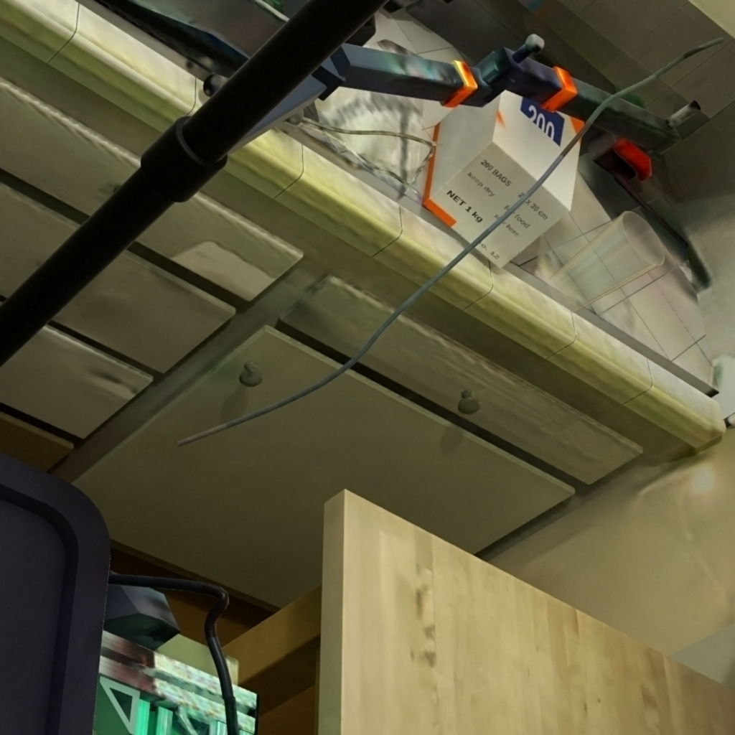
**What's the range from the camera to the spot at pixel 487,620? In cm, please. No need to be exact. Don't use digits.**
one hundred fifty-one centimetres

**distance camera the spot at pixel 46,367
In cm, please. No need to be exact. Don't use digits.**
two hundred one centimetres

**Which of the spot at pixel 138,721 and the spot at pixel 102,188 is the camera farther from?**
the spot at pixel 102,188

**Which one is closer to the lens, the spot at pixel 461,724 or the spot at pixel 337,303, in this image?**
the spot at pixel 461,724

